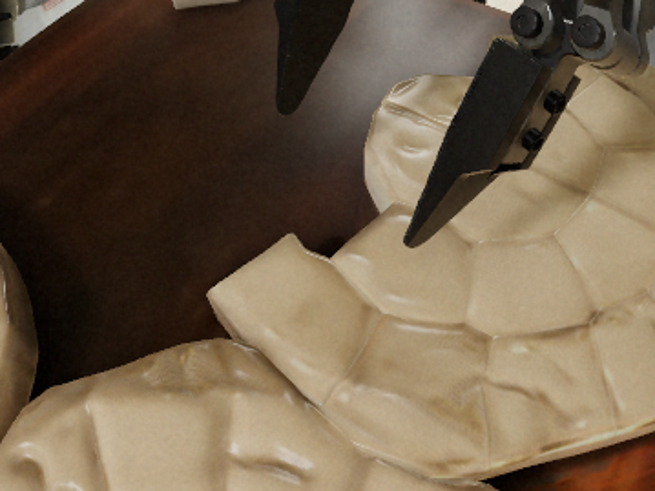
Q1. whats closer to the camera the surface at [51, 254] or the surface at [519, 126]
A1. The surface at [519, 126].

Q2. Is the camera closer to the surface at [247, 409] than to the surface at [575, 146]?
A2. Yes.

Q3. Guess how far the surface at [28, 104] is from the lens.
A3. 287 mm.

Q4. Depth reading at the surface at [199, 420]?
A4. 152 mm.

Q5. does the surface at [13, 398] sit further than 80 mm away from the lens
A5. Yes.

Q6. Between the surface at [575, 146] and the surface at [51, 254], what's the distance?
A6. 242 mm.

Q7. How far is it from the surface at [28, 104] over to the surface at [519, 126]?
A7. 299 mm.

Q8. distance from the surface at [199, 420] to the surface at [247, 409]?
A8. 15 mm.

